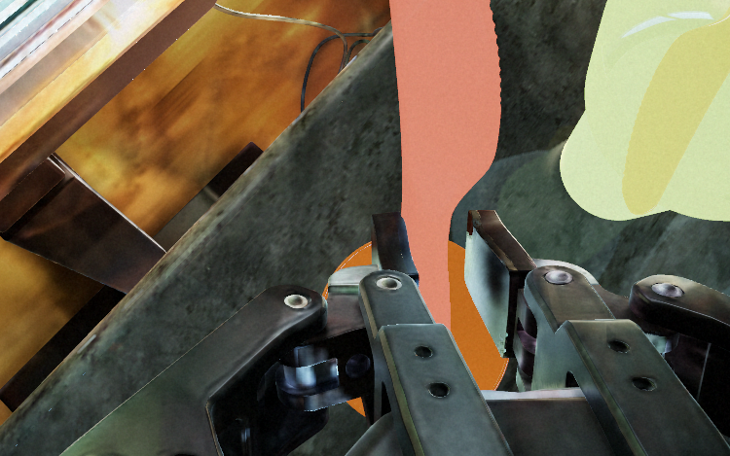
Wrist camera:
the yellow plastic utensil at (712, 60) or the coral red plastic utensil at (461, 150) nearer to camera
the coral red plastic utensil
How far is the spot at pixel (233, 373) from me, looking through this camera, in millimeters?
100 mm
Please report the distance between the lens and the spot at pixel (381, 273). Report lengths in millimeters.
129 mm
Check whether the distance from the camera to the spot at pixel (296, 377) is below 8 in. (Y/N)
Y
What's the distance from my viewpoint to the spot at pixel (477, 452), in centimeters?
7.8 cm
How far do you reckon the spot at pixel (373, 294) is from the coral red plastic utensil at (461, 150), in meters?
0.043 m
